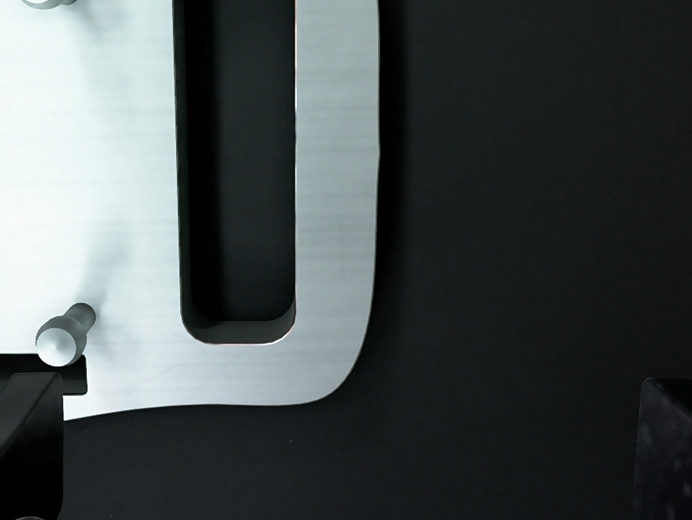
Distance from the fingertips to pixel (x=625, y=214): thirteen centimetres.
Aiming the tool tip at pixel (x=489, y=104) without moving forward requires four centimetres to the right and four centimetres up.
Pixel (x=489, y=104) lies ahead of the gripper tips, along the gripper axis, by ten centimetres.
